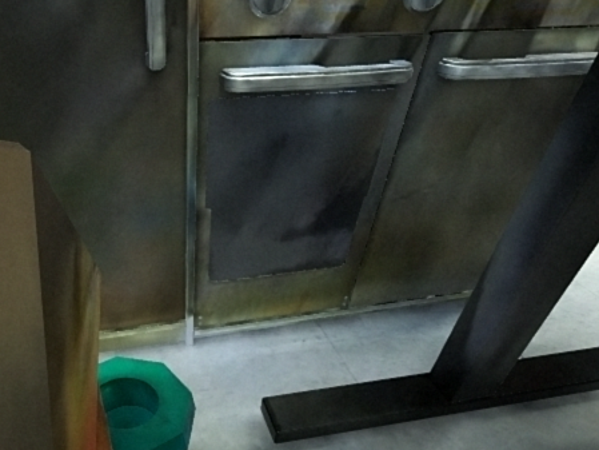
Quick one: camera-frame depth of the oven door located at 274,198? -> 698 millimetres
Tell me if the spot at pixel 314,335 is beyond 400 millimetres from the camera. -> yes
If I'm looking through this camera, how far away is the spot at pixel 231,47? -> 581 millimetres
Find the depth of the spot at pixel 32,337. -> 95 millimetres
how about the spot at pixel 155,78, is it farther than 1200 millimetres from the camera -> no
